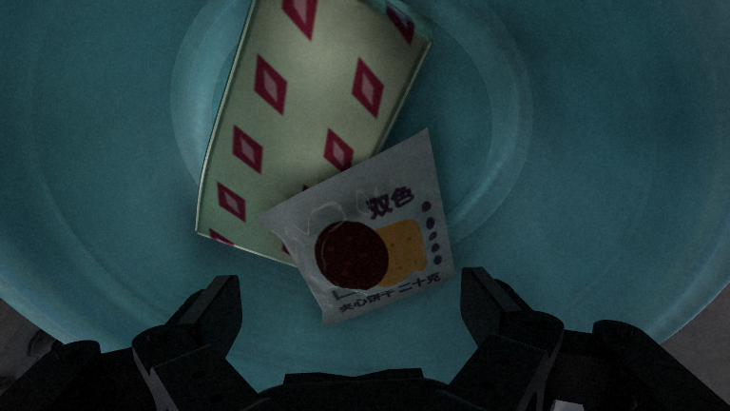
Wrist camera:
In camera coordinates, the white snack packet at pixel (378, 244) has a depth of 7.1 inches.
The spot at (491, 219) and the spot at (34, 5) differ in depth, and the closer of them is the spot at (34, 5).
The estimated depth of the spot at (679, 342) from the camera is 8.5 inches.
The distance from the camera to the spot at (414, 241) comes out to 7.3 inches.
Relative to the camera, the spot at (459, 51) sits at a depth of 6.2 inches.
